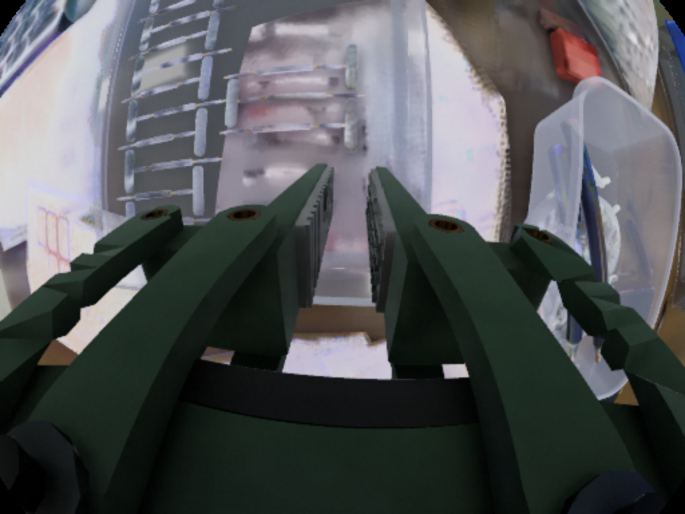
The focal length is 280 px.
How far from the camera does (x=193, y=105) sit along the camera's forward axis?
13.8cm

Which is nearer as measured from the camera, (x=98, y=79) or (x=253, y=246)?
(x=253, y=246)

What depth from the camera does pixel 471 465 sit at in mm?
15

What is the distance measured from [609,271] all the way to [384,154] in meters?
0.178

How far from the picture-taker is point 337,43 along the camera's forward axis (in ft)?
0.432

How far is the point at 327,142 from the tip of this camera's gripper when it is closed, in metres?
0.048

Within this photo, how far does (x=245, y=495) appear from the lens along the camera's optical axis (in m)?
0.013

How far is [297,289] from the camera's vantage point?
0.208 feet

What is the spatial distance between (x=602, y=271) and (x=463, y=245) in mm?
161

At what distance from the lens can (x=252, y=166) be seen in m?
0.151

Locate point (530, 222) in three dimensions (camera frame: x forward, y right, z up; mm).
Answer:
(140, 112, 20)

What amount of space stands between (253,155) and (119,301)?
0.162 m

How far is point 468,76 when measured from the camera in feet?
0.435

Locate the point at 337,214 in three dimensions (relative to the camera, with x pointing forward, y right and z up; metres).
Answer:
(0.155, -0.003, 0.023)

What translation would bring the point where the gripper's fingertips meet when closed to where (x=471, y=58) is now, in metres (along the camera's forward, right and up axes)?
(0.012, 0.076, 0.095)

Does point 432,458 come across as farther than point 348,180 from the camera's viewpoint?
No

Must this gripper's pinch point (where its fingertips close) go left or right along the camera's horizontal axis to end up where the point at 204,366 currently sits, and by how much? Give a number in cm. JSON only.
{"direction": "left", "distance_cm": 1.6}

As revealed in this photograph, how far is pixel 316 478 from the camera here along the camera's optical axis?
0.050ft

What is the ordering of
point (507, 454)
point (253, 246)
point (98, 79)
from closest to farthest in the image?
point (507, 454) → point (253, 246) → point (98, 79)

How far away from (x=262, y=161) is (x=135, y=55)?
0.474ft

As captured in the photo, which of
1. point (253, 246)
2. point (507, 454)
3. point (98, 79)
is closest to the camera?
point (507, 454)

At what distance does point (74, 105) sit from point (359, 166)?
0.260 meters

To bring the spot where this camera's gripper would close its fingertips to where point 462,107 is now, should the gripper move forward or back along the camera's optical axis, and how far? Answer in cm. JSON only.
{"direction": "forward", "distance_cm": 2.0}

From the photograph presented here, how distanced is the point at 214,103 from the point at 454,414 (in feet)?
0.595

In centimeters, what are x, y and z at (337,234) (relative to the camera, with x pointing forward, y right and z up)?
(15.8, -0.3, 1.2)

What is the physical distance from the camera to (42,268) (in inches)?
6.90

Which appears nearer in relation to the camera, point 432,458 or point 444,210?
point 432,458
